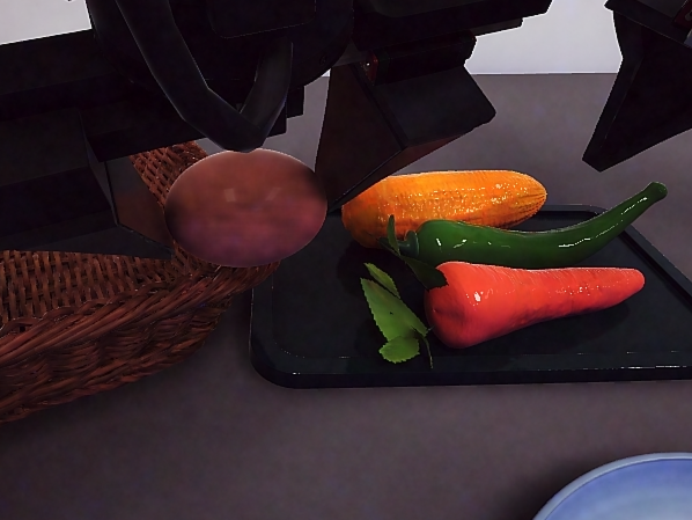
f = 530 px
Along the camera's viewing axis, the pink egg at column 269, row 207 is 6.9 in out.
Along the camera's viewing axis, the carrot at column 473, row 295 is 9.7 in out.
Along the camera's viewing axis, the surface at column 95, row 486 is 8.0 in out.
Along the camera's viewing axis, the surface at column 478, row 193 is 12.8 in out.
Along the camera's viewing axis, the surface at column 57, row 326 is 7.0 in out.
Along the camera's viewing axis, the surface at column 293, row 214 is 7.1 in out.
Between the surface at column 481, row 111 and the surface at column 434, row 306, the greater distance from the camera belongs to the surface at column 434, row 306.
